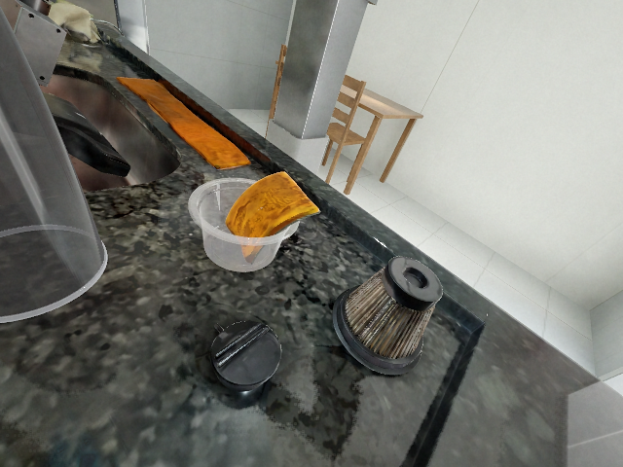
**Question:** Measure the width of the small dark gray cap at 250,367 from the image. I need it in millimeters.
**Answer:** 50

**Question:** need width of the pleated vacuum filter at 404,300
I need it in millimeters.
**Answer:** 90

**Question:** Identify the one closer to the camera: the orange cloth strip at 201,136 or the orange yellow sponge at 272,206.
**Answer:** orange yellow sponge

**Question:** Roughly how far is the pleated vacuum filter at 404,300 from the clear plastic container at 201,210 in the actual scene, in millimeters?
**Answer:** 208

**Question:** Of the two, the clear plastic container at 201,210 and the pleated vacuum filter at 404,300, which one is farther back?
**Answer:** clear plastic container

